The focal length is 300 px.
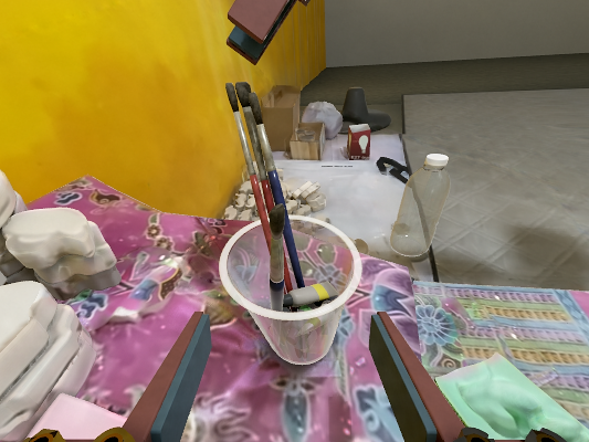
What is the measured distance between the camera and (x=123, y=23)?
52.2 centimetres

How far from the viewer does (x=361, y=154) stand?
45.19 inches

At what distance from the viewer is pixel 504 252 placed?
68.9 cm

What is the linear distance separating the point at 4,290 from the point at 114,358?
0.243 ft

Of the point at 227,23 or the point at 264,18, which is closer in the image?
the point at 264,18

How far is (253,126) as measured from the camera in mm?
171

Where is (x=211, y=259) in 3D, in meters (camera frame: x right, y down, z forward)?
(-0.073, 0.034, 0.265)

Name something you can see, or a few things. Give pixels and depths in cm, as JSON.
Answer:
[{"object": "clear plastic bottle", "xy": [433, 193], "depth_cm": 60.9}, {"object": "small open box", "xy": [303, 137], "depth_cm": 123.8}]

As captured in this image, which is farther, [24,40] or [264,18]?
[24,40]

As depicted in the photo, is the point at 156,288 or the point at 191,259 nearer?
the point at 156,288

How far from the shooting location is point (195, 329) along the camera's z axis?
131 millimetres

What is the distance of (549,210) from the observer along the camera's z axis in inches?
31.63

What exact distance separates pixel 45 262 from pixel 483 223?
0.866m

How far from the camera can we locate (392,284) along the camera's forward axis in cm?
24.7

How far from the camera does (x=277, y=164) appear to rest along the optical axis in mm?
1201

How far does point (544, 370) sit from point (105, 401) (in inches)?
14.07

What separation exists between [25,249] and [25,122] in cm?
28.0

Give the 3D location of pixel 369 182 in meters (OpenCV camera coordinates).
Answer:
(0.249, -0.127, 1.015)
